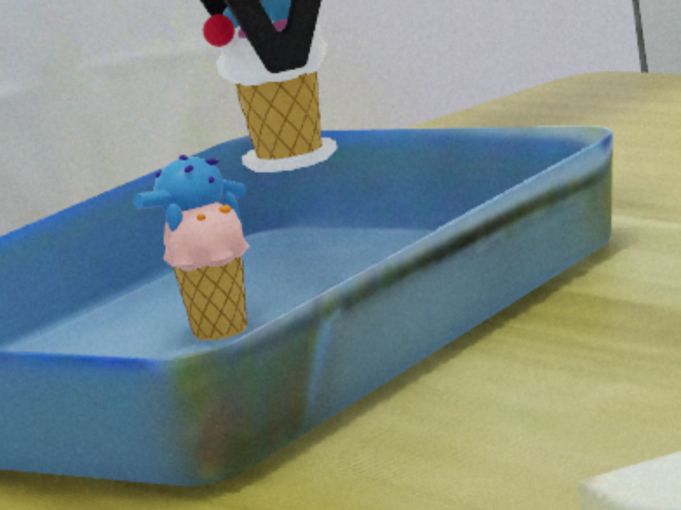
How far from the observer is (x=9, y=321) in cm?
83.3

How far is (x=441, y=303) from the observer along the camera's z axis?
74.7 cm

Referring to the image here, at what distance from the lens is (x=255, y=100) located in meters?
0.837

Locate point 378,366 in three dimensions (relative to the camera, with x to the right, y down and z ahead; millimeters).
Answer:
(12, 36, 720)

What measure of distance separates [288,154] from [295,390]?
0.589ft

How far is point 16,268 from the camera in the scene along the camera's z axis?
0.839m

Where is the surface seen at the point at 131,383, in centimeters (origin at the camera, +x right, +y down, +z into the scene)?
(-6.1, 3.7, 65.4)

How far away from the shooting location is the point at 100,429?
0.671 m

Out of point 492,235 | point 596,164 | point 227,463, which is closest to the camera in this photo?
point 227,463

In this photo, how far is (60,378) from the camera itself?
671 millimetres

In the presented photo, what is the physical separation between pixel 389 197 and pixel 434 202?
22 millimetres

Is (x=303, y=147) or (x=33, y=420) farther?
(x=303, y=147)

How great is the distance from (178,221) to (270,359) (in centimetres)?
13.6

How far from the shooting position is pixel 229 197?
0.804m

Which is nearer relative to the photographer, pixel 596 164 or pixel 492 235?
pixel 492 235

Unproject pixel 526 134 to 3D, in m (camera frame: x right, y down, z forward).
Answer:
(0.073, -0.047, 0.874)

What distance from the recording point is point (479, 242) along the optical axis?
763 millimetres

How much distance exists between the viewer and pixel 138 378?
65.2 centimetres

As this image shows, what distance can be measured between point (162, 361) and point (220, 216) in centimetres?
15.3

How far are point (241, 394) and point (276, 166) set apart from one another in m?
0.197

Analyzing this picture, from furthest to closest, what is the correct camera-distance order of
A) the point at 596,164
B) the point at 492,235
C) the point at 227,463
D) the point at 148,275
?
the point at 148,275
the point at 596,164
the point at 492,235
the point at 227,463

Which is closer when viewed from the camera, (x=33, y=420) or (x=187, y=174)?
(x=33, y=420)
